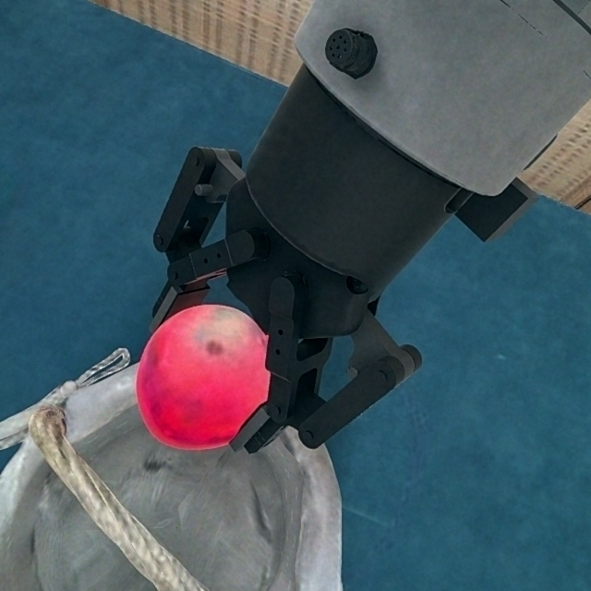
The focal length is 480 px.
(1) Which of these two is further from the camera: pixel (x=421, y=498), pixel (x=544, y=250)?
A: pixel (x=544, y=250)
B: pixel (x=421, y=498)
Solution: A
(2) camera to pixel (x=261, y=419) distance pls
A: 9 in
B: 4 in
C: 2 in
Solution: A
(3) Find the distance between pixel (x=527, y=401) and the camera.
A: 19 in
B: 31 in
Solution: A
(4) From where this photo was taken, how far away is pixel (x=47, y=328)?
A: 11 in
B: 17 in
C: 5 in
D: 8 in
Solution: B
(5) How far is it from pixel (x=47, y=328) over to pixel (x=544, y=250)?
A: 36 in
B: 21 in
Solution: B
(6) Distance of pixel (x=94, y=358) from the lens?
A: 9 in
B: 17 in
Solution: B
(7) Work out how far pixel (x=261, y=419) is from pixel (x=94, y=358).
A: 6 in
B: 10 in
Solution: B
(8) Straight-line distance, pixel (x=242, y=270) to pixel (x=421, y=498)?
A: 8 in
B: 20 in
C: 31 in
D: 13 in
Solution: D
